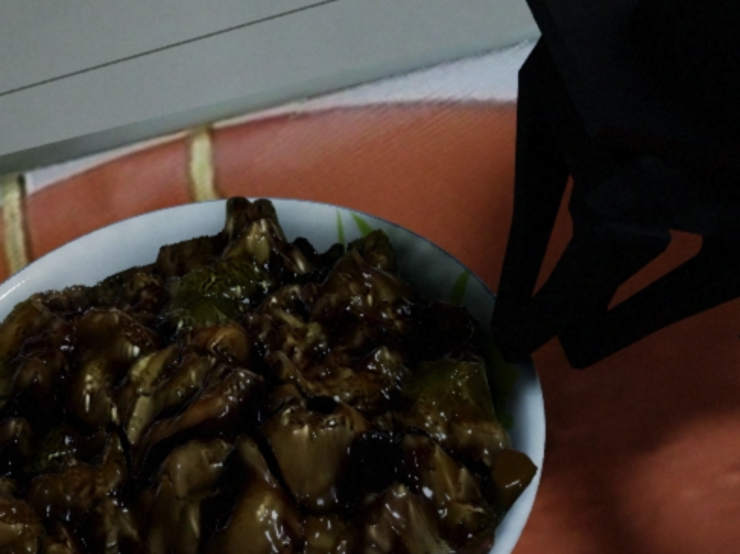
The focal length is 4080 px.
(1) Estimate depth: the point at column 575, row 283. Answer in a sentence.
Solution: From the look of it, the point at column 575, row 283 is 103.4 cm from the camera.
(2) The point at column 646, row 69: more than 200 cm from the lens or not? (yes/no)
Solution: no
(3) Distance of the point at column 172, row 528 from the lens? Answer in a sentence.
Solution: The point at column 172, row 528 appears at a camera distance of 105.1 cm.
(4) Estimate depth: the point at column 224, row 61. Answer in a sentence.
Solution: The point at column 224, row 61 has a depth from the camera of 201.8 cm.
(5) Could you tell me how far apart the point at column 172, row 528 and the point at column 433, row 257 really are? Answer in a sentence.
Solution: The 3D distance between the point at column 172, row 528 and the point at column 433, row 257 comes to 11.5 cm.
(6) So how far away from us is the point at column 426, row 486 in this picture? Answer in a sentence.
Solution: The camera sees the point at column 426, row 486 at a depth of 105.1 cm.
